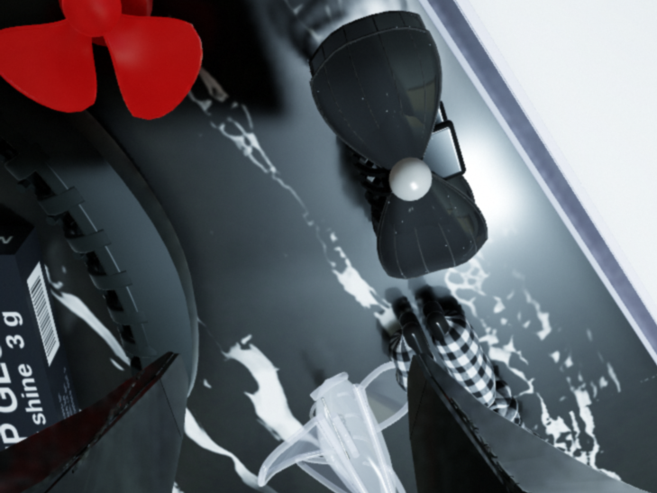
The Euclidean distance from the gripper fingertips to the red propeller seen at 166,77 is 8.3cm.
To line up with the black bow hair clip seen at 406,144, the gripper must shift right.
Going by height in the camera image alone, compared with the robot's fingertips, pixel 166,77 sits higher.
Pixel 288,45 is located 9.9cm from the end effector's fingertips.
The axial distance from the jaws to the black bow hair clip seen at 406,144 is 6.0cm.
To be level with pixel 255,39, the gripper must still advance 9.9cm.
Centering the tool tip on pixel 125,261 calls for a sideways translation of 5.5cm left.
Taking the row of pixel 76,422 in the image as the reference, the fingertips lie above it.
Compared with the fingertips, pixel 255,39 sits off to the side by 1.4cm left.
